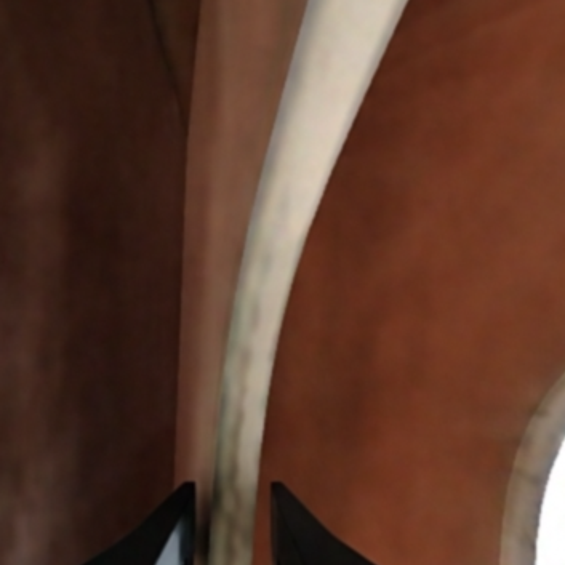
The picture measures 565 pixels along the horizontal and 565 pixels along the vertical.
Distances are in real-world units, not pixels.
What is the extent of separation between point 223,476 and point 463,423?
0.13 metres

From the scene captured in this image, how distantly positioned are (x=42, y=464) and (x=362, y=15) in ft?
0.41

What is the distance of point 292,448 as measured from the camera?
23.0 cm

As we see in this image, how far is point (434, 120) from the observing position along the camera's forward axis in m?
0.20

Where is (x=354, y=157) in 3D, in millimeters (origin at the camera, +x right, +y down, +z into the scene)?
(41, -76, 225)

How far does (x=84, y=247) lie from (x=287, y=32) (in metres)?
0.12

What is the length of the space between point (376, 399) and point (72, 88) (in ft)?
0.59

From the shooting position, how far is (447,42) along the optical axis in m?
0.19

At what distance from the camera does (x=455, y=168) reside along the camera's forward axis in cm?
18.6

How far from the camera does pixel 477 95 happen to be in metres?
0.18

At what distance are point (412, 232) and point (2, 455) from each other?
17.6cm

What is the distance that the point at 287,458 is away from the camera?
23.2cm

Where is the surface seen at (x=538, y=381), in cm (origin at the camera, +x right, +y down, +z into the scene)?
(8.8, 3.0, 16.2)

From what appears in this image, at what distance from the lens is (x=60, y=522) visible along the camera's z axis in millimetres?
120

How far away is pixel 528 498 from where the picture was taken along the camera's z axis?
0.16 m

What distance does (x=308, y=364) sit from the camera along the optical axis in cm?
23.0

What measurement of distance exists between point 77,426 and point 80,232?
0.198 feet

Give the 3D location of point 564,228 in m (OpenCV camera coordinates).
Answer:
(0.103, -0.024, 0.158)
